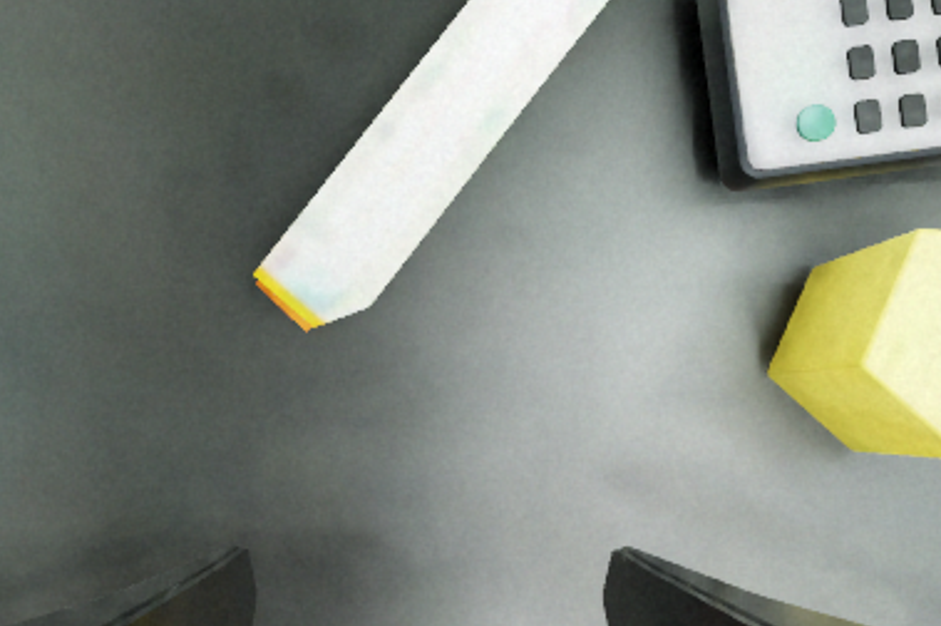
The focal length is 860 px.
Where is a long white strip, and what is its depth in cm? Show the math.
Pixel: (319, 262)
Edge pixels: (454, 21), (538, 87)
Span in the image = √((538 - 454)² + (87 - 21)²) = 107 px
Physical span ≈ 2.2 cm
Depth = focal length × physical span / span in the image = 860 × 2.2 / 107 = 17.7 cm
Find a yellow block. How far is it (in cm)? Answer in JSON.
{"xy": [900, 349], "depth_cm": 14.8}
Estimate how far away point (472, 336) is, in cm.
18.6
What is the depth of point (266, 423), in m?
0.186
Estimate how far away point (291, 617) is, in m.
0.186
